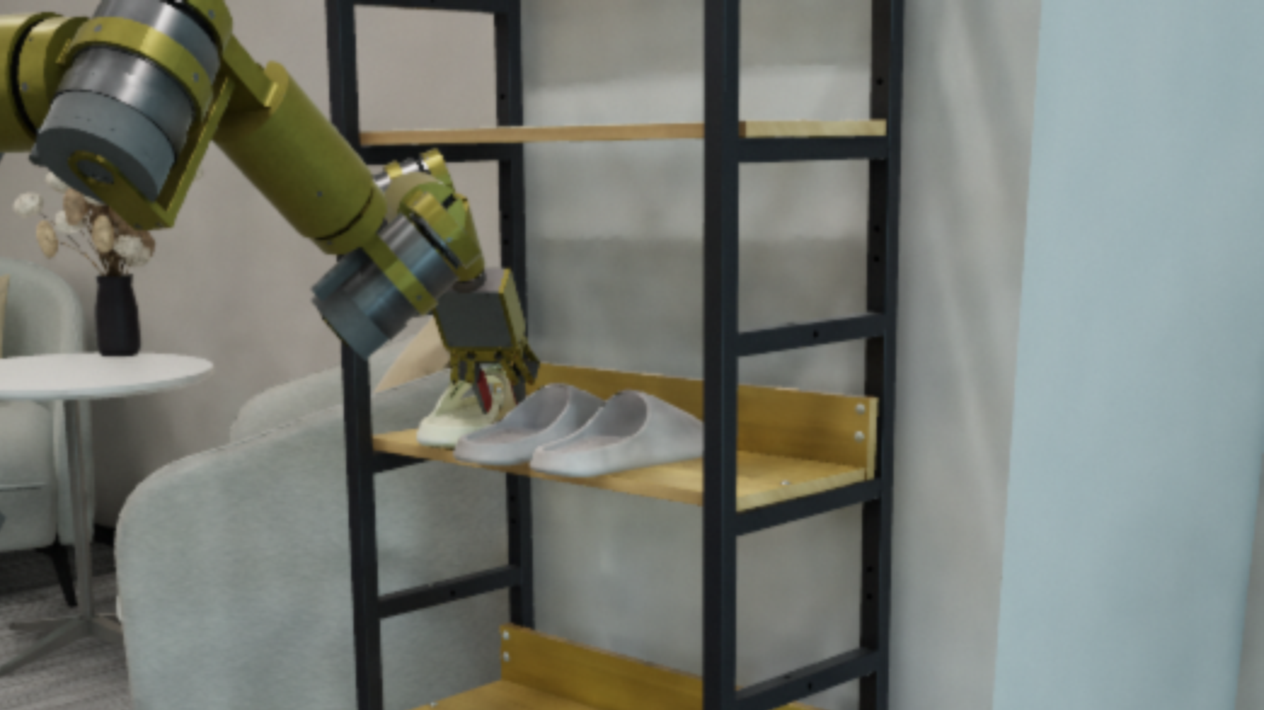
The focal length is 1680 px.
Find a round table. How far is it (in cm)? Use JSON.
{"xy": [83, 369], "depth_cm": 341.2}
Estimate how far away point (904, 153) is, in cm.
180.0
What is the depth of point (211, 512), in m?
2.544
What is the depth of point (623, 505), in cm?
219.5
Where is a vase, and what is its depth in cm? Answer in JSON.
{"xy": [122, 323], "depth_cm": 358.6}
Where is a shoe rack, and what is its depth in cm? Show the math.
Position in the image: (797, 447)
Opposite edges: (351, 560), (890, 560)
Apparent size = 890 - 351 = 539 px
Real size ≈ 66.1 cm
Depth = focal length * real size / apparent size = 1680 * 66.1 / 539 = 206.0 cm
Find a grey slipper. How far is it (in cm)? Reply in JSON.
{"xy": [669, 437], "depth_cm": 186.7}
